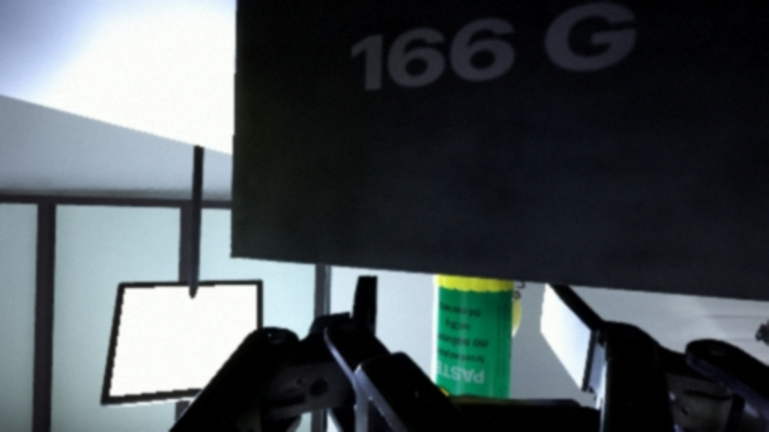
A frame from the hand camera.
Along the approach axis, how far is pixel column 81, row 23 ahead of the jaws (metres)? 0.010
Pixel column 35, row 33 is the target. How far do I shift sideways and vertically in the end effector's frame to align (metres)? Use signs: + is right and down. [-0.162, -0.099]
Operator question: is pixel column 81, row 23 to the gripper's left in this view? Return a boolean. True
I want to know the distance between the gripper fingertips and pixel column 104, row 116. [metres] 0.291
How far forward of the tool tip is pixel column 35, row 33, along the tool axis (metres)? 0.020
